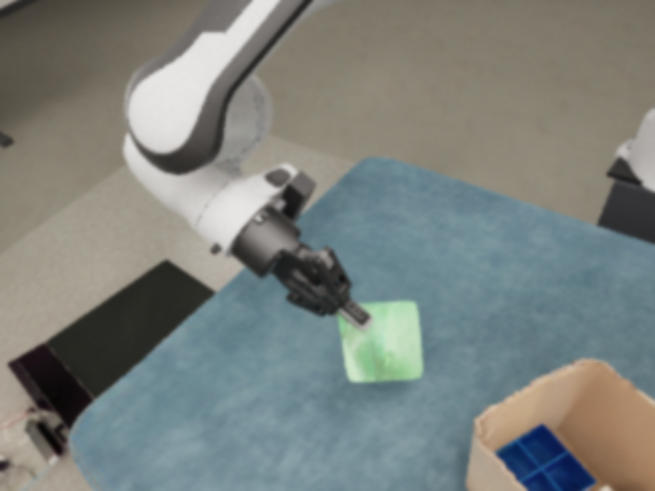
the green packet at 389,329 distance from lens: 21 inches
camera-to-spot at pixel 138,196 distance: 89 inches
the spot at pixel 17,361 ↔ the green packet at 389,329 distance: 64 inches
